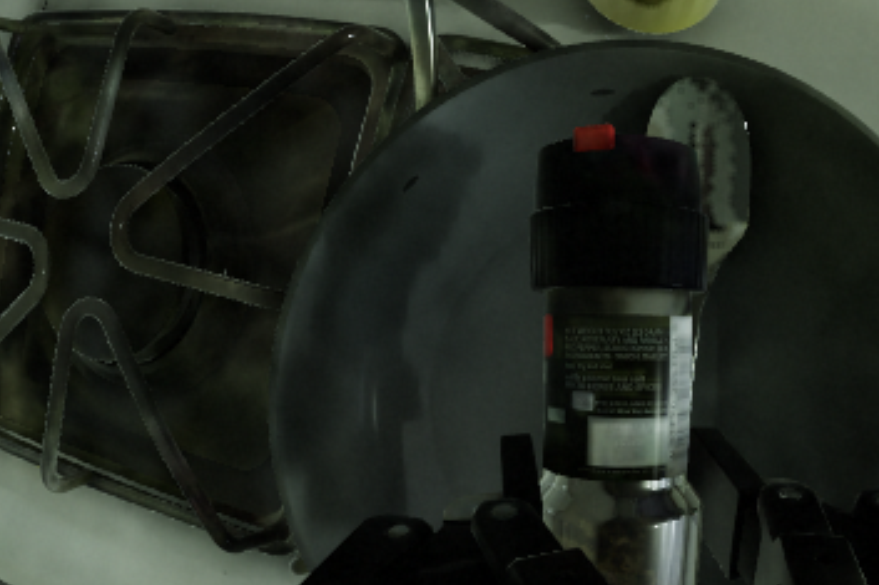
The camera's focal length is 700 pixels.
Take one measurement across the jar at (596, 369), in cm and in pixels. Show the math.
Physical size ≈ 3.3 cm
Endpoints: (542, 369), (691, 369)
Size in the image = 691 − 542 = 149 px
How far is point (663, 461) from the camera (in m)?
0.146
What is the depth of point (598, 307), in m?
0.143
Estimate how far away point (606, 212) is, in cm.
13.6
